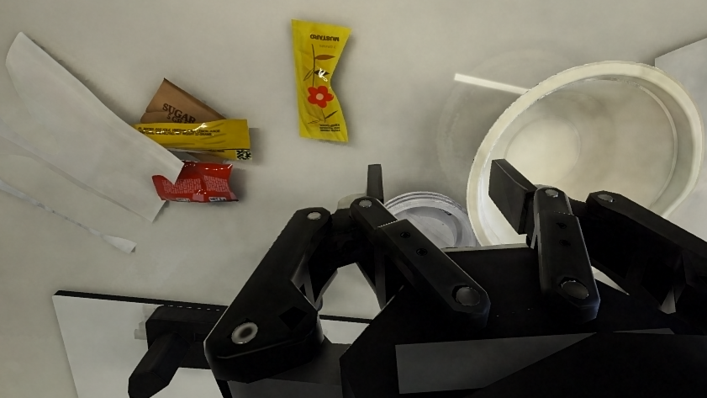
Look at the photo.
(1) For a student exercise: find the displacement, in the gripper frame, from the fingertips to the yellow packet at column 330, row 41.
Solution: Travel 5.7 centimeters to the left, 6.2 centimeters up and 7.3 centimeters forward.
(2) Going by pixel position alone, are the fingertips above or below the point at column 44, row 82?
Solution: In the picture, the fingertips are below the point at column 44, row 82.
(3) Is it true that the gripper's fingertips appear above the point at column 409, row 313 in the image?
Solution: Yes.
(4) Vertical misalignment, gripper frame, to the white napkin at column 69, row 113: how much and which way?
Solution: Looks like 1.9 centimeters up.
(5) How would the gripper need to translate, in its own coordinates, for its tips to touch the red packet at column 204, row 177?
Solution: Looks like 15.2 centimeters to the left, 2.7 centimeters down and 6.6 centimeters forward.
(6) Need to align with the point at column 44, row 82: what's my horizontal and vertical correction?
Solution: That's 23.7 centimeters to the left and 3.9 centimeters up.
